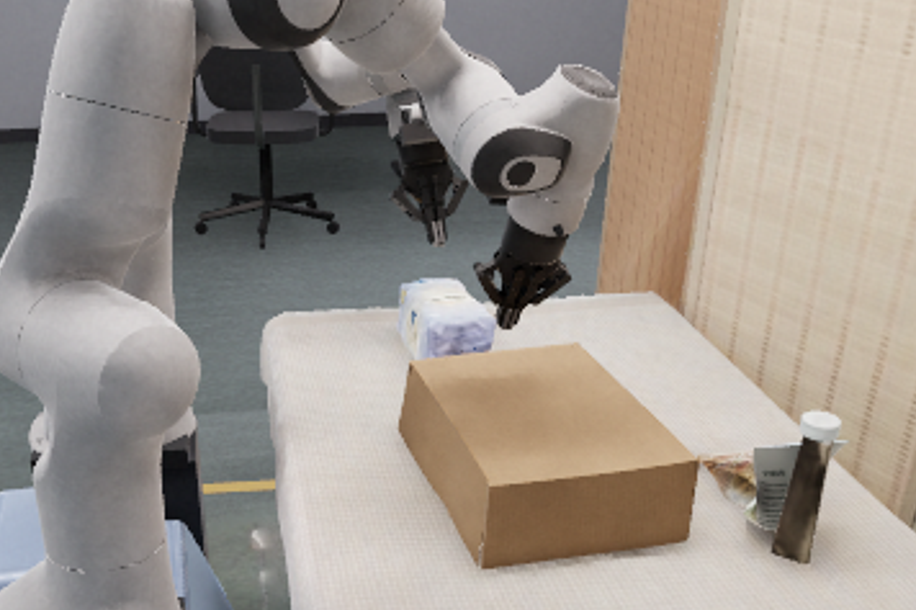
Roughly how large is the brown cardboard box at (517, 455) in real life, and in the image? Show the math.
Physical size ≈ 31.8 cm
Edges: (420, 468), (674, 436)
Apparent size = √((674 - 420)² + (468 - 436)²) = 256 px
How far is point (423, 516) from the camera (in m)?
1.319
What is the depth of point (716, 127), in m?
1.753
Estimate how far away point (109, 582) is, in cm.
95.0
